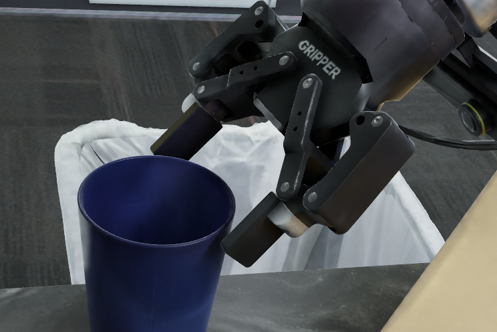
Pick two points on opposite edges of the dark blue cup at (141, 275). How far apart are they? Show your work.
True span ≈ 7.2 cm
Endpoints: (84, 281), (221, 268)
Span in the image = √((221 − 84)² + (281 − 268)²) = 138 px
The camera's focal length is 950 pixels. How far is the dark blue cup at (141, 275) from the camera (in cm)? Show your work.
Distance = focal length × true span / span in the image = 950 × 7.2 / 138 = 49.6 cm
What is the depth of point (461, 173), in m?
2.445
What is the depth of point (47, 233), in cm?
198.6
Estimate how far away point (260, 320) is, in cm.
60.8
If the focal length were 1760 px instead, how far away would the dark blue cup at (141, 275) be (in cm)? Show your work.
Distance = focal length × true span / span in the image = 1760 × 7.2 / 138 = 91.8 cm
